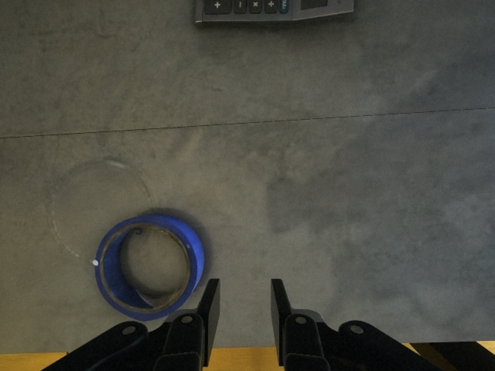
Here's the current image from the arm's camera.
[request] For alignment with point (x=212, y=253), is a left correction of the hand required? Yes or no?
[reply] Yes.
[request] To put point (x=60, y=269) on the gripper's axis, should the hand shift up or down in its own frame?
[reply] Down.
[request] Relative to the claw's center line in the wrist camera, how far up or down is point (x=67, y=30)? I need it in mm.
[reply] Up: 216 millimeters.
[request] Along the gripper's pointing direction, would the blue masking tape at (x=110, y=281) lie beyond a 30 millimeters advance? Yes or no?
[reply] Yes.
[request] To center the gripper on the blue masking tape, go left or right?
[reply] Left.
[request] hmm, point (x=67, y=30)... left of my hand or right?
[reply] Left.
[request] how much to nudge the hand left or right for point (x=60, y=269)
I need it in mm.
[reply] Left: 188 millimeters.
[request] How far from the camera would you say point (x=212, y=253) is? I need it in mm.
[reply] Roughly 224 millimeters.
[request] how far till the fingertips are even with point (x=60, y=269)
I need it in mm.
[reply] Roughly 100 millimeters.
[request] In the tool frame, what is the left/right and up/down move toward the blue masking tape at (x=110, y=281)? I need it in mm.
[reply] Left: 125 millimeters, down: 26 millimeters.
